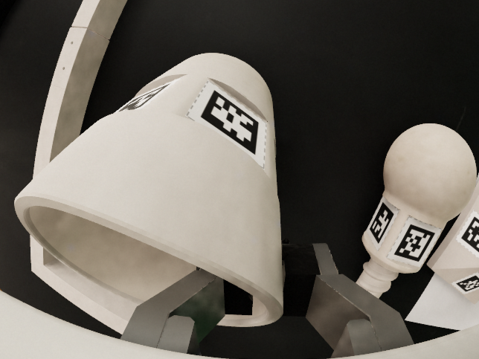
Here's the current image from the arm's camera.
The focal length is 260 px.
In the camera picture, the jaws need to travel toward the white light bulb at [436, 173] by going up.
Depth-wise, along the approach, the white light bulb at [436, 173] lies in front of the fingers by 0.029 m.
The lateral shift required before the jaws line up with the white light bulb at [436, 173] is 0.082 m right.
